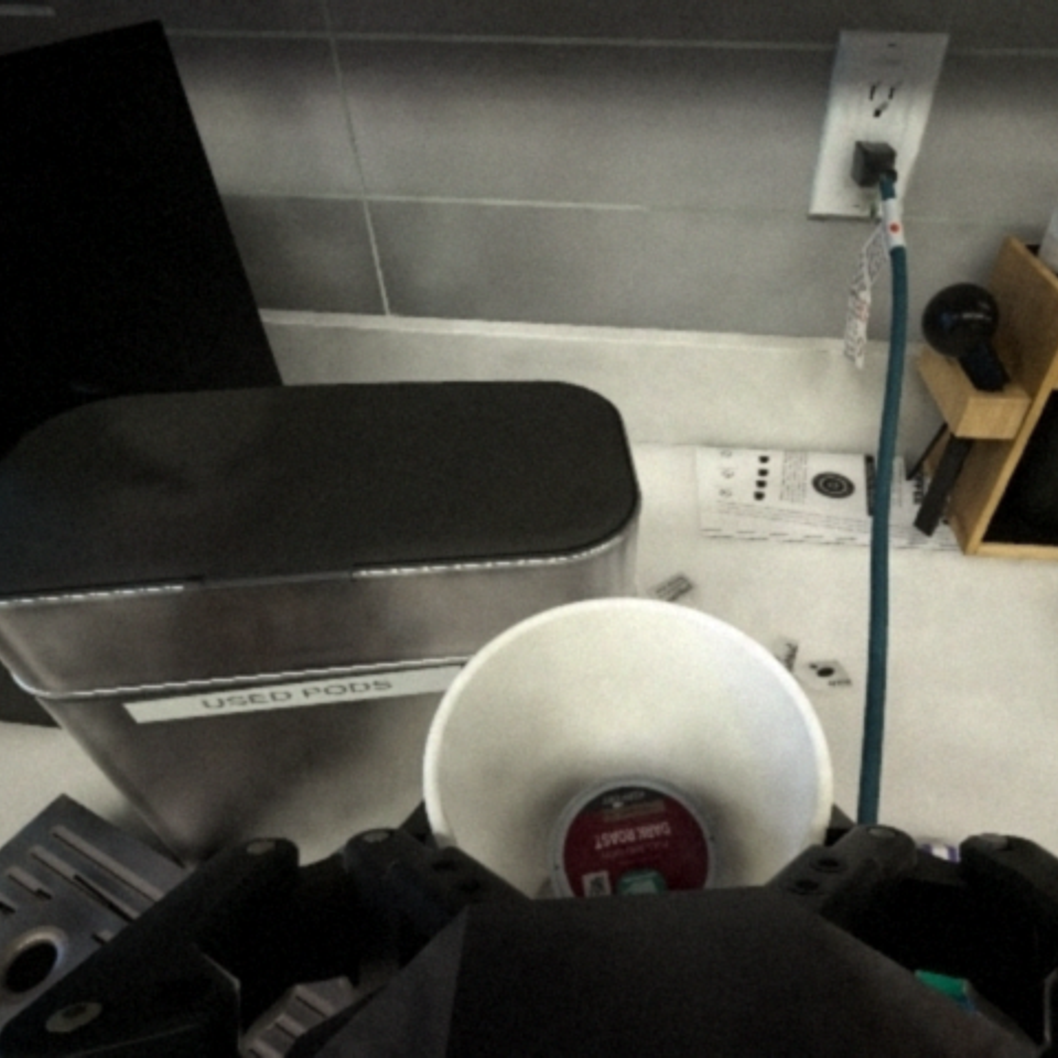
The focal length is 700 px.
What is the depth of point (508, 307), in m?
0.600
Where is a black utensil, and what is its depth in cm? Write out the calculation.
Location: (953, 309)
Edges: (954, 282), (970, 381)
Size in pixels = √((970 − 954)² + (381 − 282)²) = 100 px
Real size ≈ 6.7 cm
Distance from the camera = focal length × real size ÷ size in pixels = 700 × 6.7 ÷ 100 = 46.9 cm
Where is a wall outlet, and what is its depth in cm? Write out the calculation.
Location: (873, 95)
Edges: (824, 112), (925, 130)
Size in pixels = √((925 − 824)² + (130 − 112)²) = 103 px
Real size ≈ 7.0 cm
Distance from the camera = focal length × real size ÷ size in pixels = 700 × 7.0 ÷ 103 = 47.6 cm
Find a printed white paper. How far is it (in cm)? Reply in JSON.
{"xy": [774, 488], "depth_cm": 59.8}
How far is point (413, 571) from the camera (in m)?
0.228
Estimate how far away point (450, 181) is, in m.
0.536
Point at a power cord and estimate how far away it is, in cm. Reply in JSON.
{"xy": [873, 717], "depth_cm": 30.6}
